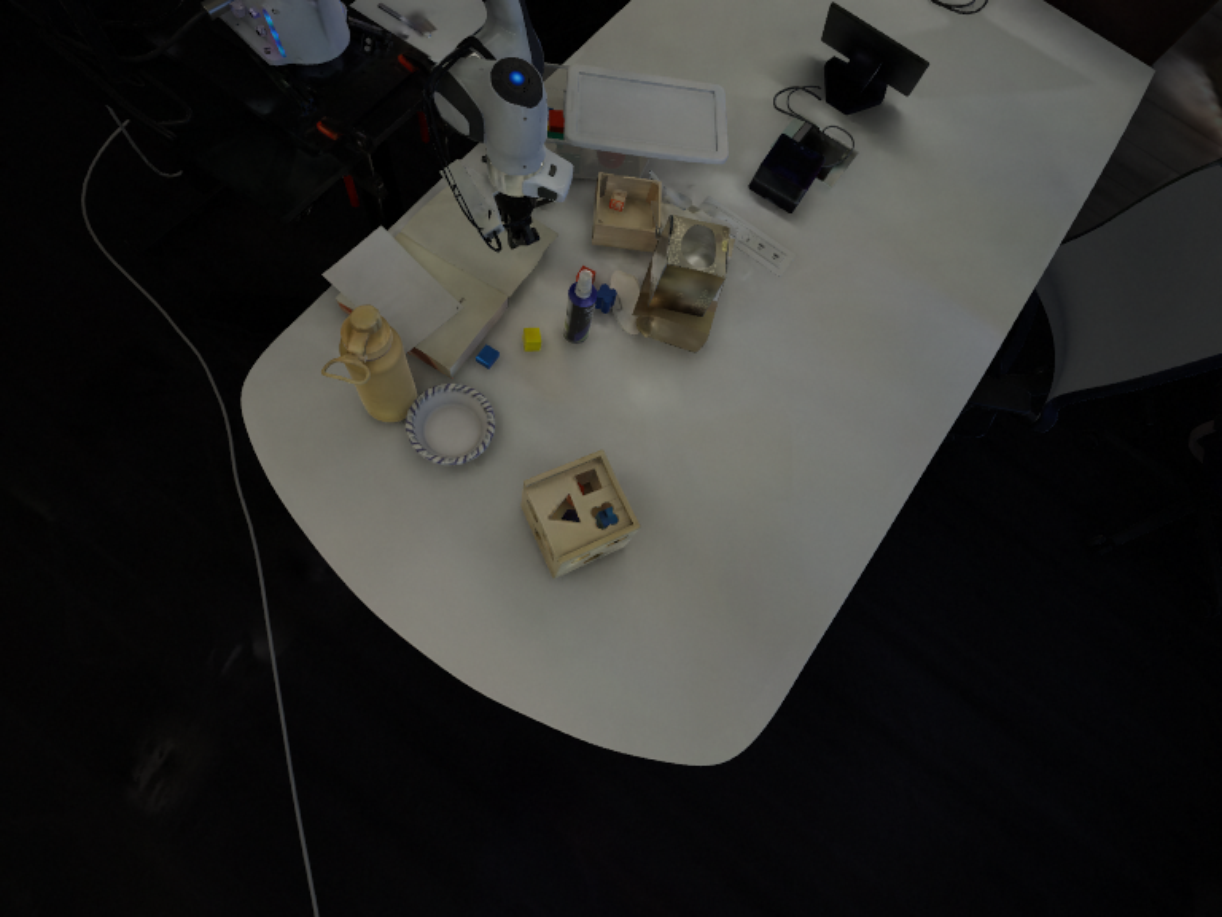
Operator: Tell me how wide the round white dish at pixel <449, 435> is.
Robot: 14.9cm.
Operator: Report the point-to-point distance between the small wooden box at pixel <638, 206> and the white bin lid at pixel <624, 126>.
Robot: 15.4cm.
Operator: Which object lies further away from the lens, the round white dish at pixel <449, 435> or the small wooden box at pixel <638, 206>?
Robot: The small wooden box.
